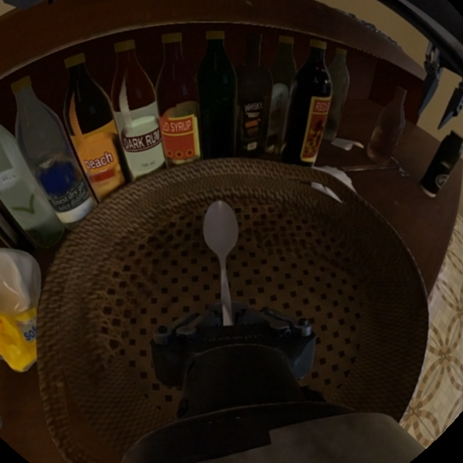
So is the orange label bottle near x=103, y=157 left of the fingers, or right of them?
left

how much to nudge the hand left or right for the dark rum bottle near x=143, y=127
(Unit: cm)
left by 11.9 cm

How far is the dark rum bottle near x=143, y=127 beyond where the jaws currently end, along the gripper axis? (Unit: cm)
around 5.1 cm

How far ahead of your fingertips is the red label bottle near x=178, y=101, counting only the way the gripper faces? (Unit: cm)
around 4.3 cm

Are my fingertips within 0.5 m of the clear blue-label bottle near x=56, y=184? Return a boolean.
true

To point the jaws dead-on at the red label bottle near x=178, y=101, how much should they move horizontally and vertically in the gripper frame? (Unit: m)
left by 0.066 m; up by 0.266 m

